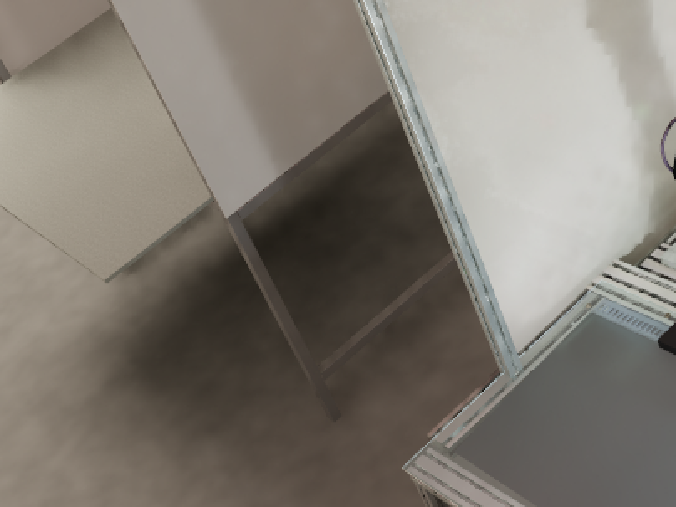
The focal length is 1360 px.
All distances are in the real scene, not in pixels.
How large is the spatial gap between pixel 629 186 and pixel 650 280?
0.586ft

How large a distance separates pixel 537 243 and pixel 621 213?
0.222 m

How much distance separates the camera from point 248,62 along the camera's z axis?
3.078 metres

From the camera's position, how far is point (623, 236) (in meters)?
2.554

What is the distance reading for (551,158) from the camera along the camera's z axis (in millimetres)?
2354

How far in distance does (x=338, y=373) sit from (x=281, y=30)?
109.1 cm

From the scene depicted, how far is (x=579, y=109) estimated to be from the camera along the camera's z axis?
236.1 cm

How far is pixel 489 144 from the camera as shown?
2246 millimetres

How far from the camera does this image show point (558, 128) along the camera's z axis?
2340 mm

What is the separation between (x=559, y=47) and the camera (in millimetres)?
2278

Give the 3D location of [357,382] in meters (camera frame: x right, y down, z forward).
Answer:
(0.053, 0.355, 3.731)

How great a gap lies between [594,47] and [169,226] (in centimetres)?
121.7

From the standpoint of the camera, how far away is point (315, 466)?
355.0 cm

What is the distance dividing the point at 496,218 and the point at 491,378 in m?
0.314

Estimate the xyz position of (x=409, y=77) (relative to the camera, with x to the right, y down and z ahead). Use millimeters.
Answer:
(107, -264, 2042)

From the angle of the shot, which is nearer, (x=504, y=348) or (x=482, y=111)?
(x=482, y=111)

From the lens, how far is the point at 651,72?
2.453 meters

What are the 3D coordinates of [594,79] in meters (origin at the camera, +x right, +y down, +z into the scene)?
(0.448, -0.303, 2.360)

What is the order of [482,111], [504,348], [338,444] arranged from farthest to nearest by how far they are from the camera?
[338,444]
[504,348]
[482,111]

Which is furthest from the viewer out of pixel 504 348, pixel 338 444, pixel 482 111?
pixel 338 444

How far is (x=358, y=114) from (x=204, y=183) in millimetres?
442
